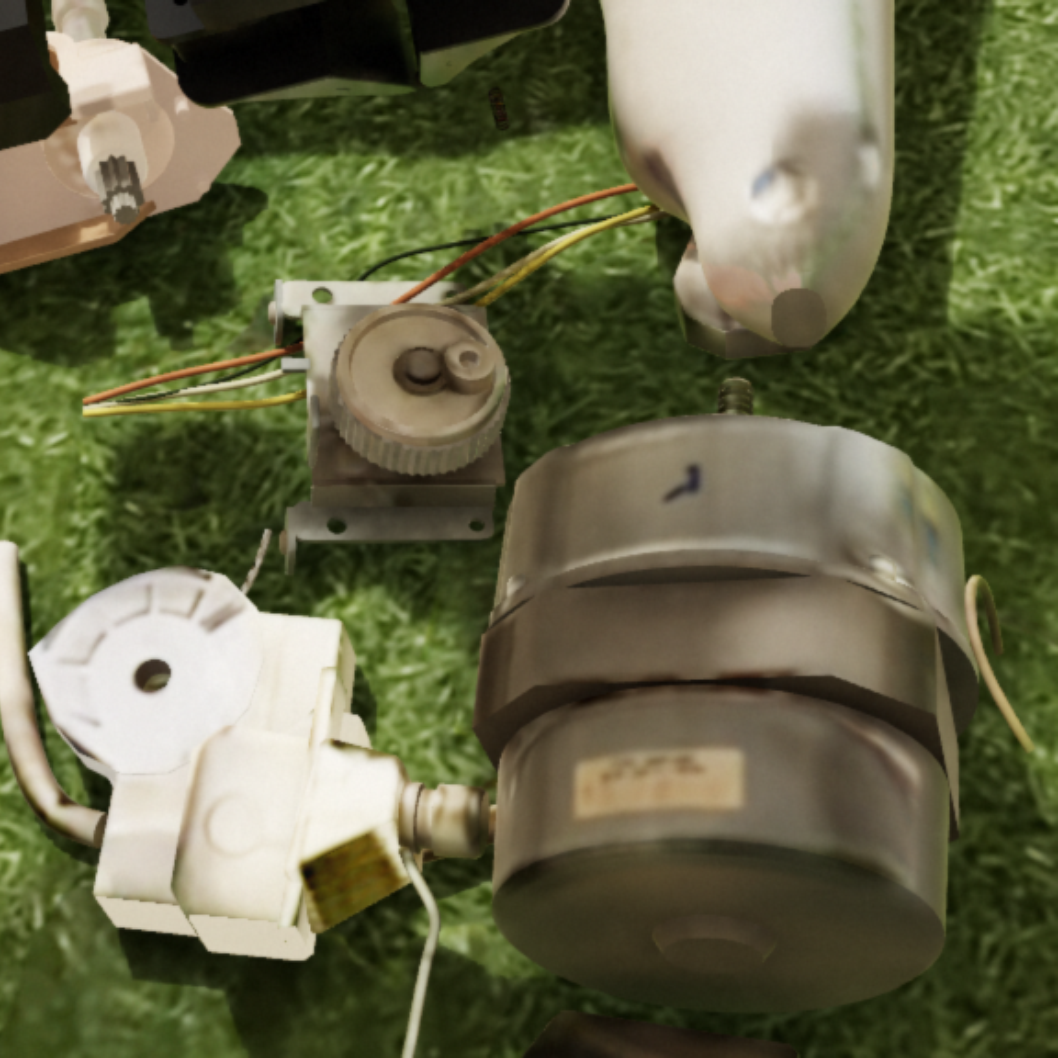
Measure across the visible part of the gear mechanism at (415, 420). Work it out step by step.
Physical size ≈ 4.0 cm
Edge pixels: (306, 425), (504, 416)
Size in the image = √((504 - 306)² + (425 - 416)²) = 198 px
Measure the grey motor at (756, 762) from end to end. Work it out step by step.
Physical size ≈ 10.4 cm
Edge pixels: (718, 403), (783, 1011)
Size in the image = √((783 - 718)² + (1011 - 403)²) = 611 px
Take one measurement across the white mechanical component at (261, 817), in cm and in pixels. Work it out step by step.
Physical size ≈ 5.9 cm
Edge pixels: (129, 927), (365, 732)
Size in the image = √((365 - 129)² + (927 - 732)²) = 306 px
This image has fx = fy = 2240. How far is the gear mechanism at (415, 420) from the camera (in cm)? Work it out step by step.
Distance = focal length × physical size / size in the image = 2240 × 4.0 / 198 = 45.3 cm
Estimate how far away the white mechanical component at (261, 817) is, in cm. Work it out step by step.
Distance = focal length × physical size / size in the image = 2240 × 5.9 / 306 = 43.2 cm
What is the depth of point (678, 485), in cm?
36.3
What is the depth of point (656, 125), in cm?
46.0
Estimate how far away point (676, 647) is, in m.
0.352
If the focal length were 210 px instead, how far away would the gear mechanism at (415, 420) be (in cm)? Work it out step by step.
Distance = focal length × physical size / size in the image = 210 × 4.0 / 198 = 4.2 cm
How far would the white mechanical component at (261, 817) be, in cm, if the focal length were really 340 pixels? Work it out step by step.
Distance = focal length × physical size / size in the image = 340 × 5.9 / 306 = 6.6 cm
